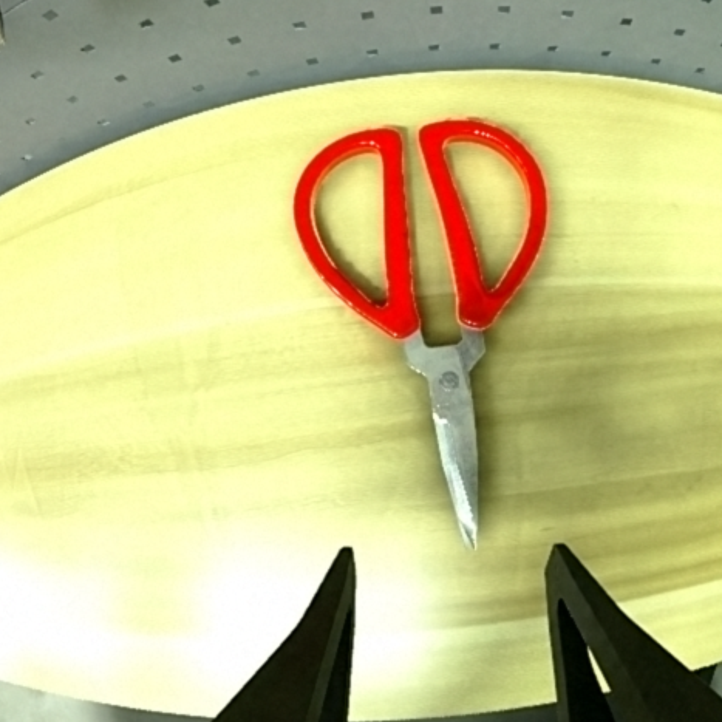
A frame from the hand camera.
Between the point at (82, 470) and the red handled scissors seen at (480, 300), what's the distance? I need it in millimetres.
185 mm.
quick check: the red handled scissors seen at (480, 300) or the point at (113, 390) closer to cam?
The red handled scissors seen at (480, 300).
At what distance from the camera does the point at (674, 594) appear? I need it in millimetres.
162 mm.
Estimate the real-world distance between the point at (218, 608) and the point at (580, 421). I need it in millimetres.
172 mm.
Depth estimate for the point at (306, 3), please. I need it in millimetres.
135 mm.
